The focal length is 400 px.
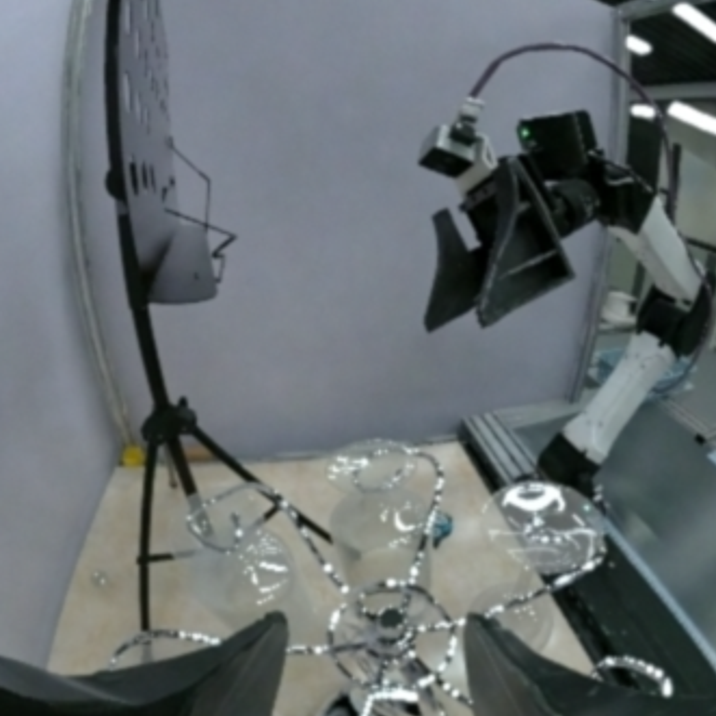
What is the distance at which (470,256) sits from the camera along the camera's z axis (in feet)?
1.184

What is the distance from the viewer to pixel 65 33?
373 mm

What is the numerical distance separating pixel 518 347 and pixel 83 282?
859mm

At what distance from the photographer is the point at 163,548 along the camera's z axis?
527mm

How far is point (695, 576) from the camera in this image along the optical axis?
385mm

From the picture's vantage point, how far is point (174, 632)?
5.04 inches

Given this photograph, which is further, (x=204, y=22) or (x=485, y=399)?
(x=485, y=399)

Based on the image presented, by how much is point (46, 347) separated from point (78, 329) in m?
0.112

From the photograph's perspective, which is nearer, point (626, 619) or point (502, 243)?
point (502, 243)

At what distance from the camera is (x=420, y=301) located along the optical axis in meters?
0.712

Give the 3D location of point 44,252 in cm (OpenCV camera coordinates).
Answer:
(-50.5, -15.5, 47.8)

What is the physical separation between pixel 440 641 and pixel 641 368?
1.470 feet

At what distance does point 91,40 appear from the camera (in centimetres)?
40.7

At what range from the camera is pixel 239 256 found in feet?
2.059

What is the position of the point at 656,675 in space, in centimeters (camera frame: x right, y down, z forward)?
(11.9, 14.0, 9.4)

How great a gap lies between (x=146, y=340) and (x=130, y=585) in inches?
15.30

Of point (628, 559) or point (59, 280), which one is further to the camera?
point (59, 280)

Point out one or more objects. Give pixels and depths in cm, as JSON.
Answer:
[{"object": "black music stand", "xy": [176, 286], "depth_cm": 19.6}, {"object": "clear wine glass", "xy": [247, 578], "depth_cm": 19.4}]
